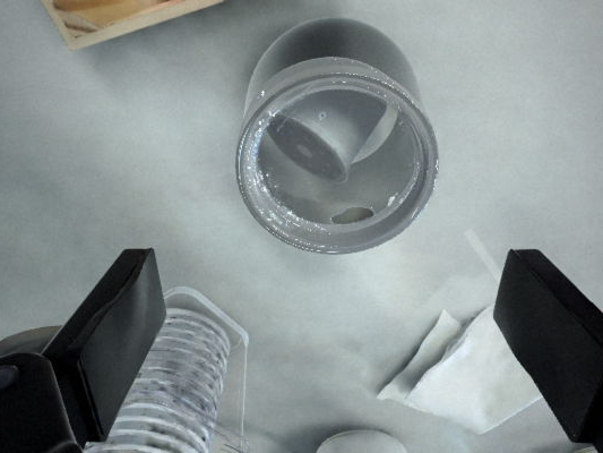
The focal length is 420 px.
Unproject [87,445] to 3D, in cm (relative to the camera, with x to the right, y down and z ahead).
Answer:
(-14.4, 14.8, 28.5)

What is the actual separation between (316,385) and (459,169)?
271 millimetres

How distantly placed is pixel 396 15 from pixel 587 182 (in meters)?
0.179

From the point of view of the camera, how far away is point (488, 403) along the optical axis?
411 mm

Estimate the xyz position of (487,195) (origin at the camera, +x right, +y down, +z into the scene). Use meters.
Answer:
(0.133, -0.022, 0.295)

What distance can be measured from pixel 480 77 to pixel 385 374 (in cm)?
29.4

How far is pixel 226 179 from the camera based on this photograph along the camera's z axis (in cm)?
29.6

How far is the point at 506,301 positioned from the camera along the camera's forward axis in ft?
0.324

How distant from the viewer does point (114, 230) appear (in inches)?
12.85

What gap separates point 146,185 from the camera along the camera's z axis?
30.2 cm

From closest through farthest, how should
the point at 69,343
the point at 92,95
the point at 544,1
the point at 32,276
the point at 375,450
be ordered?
the point at 69,343 < the point at 544,1 < the point at 92,95 < the point at 32,276 < the point at 375,450

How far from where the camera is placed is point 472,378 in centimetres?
39.0

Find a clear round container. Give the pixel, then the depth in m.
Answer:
(317, 165), 0.167 m

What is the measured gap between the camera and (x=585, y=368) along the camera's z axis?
72mm

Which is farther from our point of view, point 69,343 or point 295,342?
point 295,342

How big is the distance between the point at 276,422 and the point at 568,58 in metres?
0.442

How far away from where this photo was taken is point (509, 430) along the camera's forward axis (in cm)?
47.2

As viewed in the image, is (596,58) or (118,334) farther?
(596,58)
